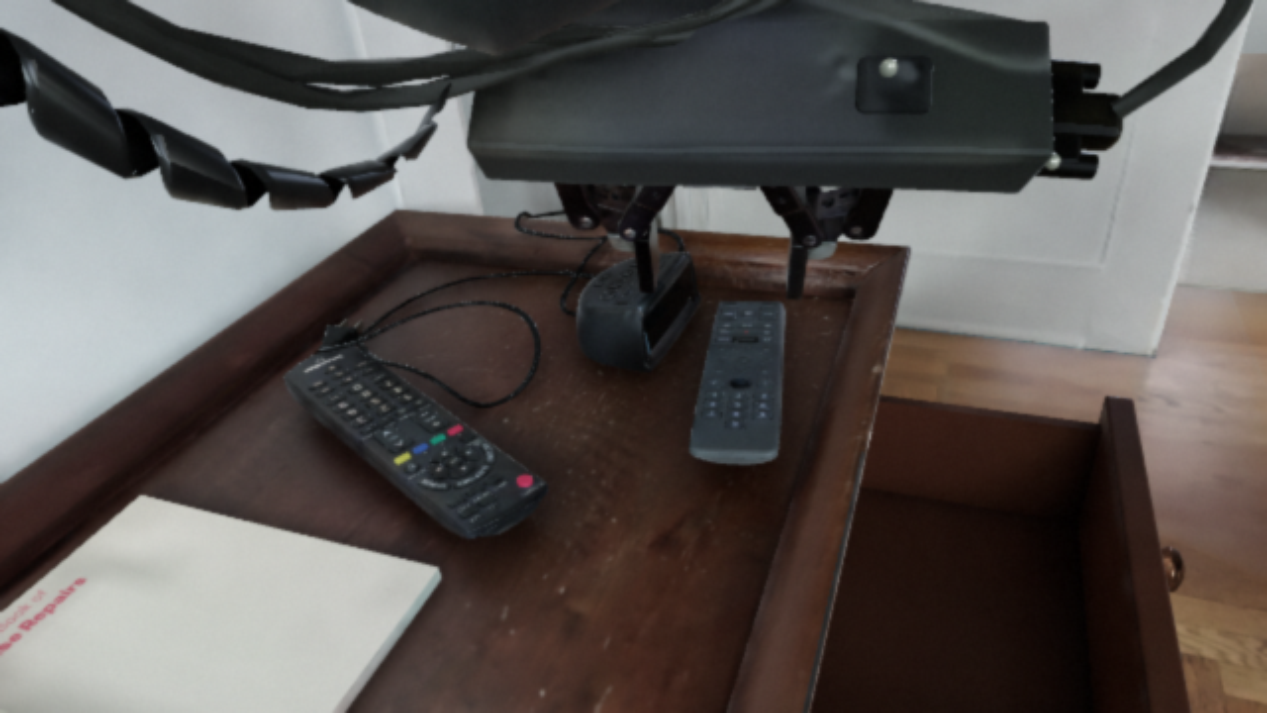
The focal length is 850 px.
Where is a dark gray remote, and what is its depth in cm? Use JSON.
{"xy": [753, 363], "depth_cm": 49.6}
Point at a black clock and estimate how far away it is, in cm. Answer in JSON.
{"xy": [626, 335], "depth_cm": 52.5}
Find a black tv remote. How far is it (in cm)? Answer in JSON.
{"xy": [466, 476], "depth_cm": 42.7}
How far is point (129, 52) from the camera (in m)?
0.530
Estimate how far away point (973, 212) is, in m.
1.601
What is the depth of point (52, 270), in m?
0.502
